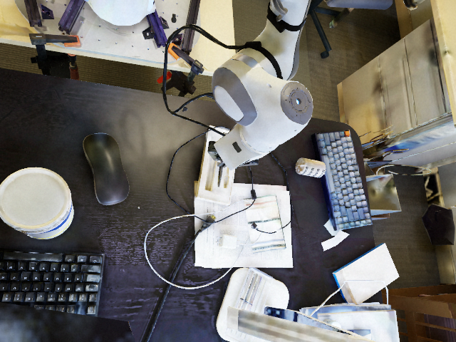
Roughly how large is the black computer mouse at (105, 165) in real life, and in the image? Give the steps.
True size ≈ 16.8 cm
Edge pixels: (97, 133), (116, 203)
Apparent size = √((116 - 97)² + (203 - 133)²) = 73 px
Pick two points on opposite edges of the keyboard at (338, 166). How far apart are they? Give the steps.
True size ≈ 30.2 cm
Edge pixels: (330, 131), (352, 227)
Apparent size = √((352 - 330)² + (227 - 131)²) = 98 px
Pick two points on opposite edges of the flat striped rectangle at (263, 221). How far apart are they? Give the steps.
True size ≈ 14.9 cm
Edge pixels: (259, 196), (269, 250)
Apparent size = √((269 - 259)² + (250 - 196)²) = 55 px
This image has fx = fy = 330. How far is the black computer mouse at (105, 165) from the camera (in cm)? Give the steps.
Depth = focal length · true size / apparent size = 330 · 16.8 / 73 = 75.9 cm
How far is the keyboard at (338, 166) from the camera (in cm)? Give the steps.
Depth = focal length · true size / apparent size = 330 · 30.2 / 98 = 101.7 cm
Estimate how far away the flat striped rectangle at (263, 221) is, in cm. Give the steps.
Depth = focal length · true size / apparent size = 330 · 14.9 / 55 = 89.4 cm
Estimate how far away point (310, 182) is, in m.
1.024
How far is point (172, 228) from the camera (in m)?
0.825
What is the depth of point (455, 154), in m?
2.075
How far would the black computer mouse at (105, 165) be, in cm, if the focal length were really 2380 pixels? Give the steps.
Depth = focal length · true size / apparent size = 2380 · 16.8 / 73 = 547.7 cm
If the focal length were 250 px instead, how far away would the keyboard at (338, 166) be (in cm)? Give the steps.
Depth = focal length · true size / apparent size = 250 · 30.2 / 98 = 77.0 cm
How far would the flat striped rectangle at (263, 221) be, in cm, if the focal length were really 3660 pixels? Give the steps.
Depth = focal length · true size / apparent size = 3660 · 14.9 / 55 = 991.5 cm
